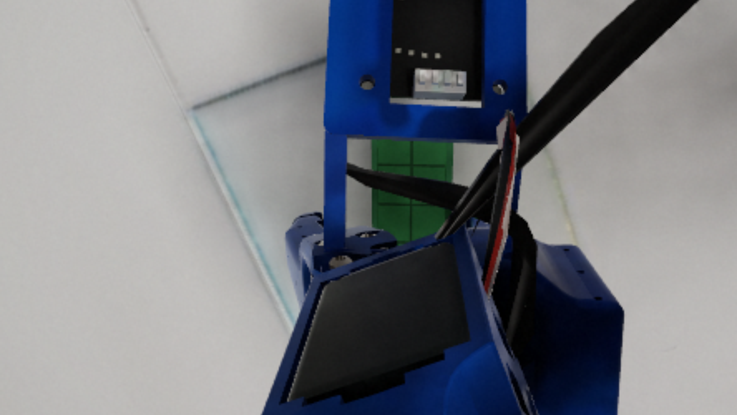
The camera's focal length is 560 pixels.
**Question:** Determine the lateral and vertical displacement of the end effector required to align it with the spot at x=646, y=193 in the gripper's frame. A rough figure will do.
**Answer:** 10 cm to the right, 0 cm up

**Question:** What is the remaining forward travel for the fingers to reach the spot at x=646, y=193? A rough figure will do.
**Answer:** approximately 3 cm

